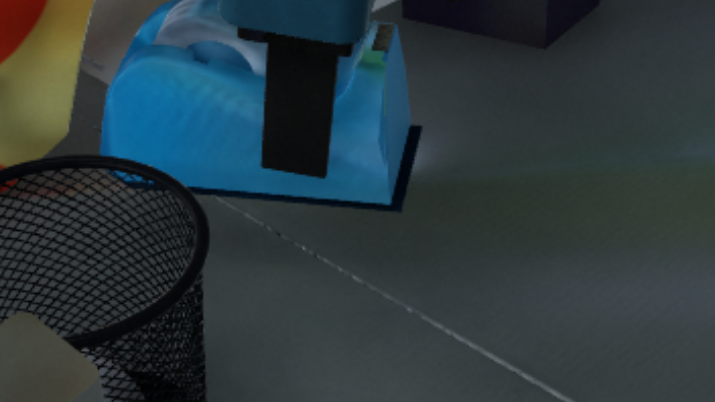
**Depth ordering question: the point at (23, 390) in front of the point at (218, 70) relative to the camera?**
Yes.

**How distant is the point at (9, 102) from the point at (368, 130)?**
160 mm.

**Between the point at (246, 70) and the point at (70, 159), which is further from where the shot was taken?**
The point at (246, 70).

